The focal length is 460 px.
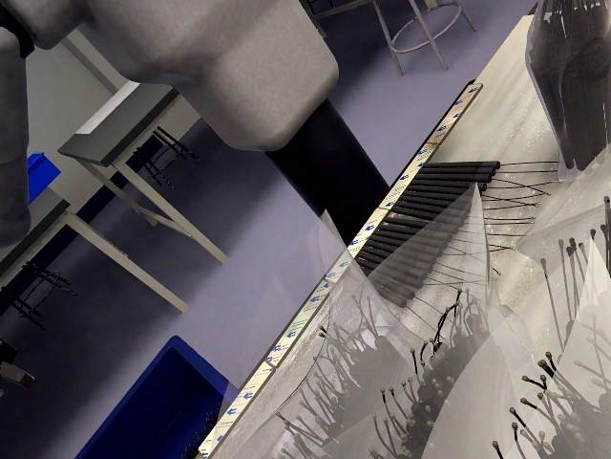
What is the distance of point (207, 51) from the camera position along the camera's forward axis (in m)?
0.532

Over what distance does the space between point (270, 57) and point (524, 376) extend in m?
0.505

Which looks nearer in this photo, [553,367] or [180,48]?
[553,367]

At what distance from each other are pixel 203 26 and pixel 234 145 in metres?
0.201

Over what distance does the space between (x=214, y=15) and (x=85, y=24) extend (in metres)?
0.153

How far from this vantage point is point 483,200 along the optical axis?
491 millimetres

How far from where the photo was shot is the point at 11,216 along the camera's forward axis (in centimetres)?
64.8

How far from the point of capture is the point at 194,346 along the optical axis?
6.569 ft

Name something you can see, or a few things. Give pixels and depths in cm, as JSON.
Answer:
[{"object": "thin black cylinder", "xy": [457, 191], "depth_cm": 51.7}]

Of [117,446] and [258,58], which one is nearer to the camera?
[258,58]

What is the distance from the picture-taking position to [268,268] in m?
2.060

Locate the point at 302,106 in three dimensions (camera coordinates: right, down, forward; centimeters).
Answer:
(-0.5, -16.6, 62.7)

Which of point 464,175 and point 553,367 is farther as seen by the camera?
point 464,175

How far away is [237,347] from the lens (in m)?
1.826

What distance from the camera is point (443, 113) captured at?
6.721ft

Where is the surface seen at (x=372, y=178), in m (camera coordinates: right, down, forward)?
(0.108, -0.082, 0.747)

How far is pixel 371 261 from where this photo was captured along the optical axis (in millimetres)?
530

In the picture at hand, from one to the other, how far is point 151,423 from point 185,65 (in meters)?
0.584
